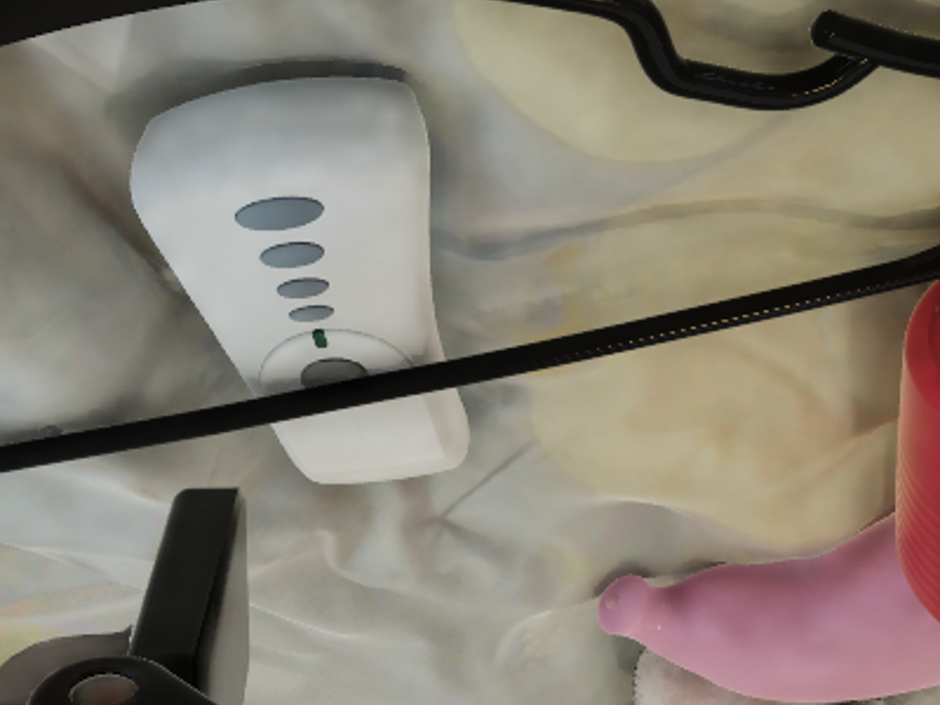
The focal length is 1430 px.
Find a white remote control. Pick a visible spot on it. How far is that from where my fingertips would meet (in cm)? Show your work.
Where the fingertips would meet: pixel (612, 509), depth ≈ 17.2 cm
White remote control: pixel (273, 236), depth ≈ 29.0 cm
Forward = object depth − fingertip depth = 29.0 − 17.2 = 11.8 cm
Right of the fingertips ≈ -5.3 cm
Down from the fingertips ≈ -3.9 cm
Straight-line distance = √(forward² + right² + down²) = √(11.8² + (-5.3)² + (-3.9)²) = 13.5 cm
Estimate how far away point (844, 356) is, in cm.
36.7
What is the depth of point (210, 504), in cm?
14.6
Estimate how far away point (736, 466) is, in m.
0.391
